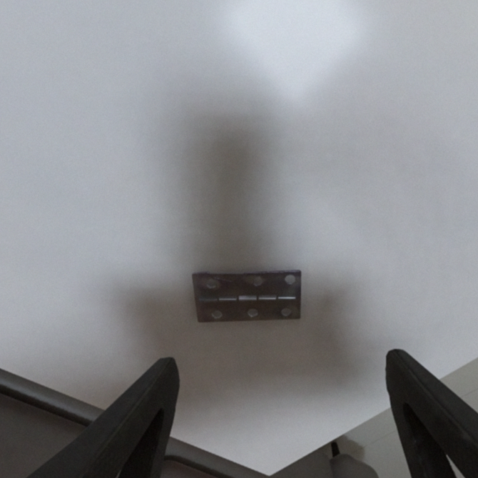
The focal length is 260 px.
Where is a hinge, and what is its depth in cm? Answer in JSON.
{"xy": [230, 285], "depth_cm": 13.3}
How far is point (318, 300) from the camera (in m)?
0.143
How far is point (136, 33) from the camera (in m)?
0.088
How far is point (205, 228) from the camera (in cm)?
12.1
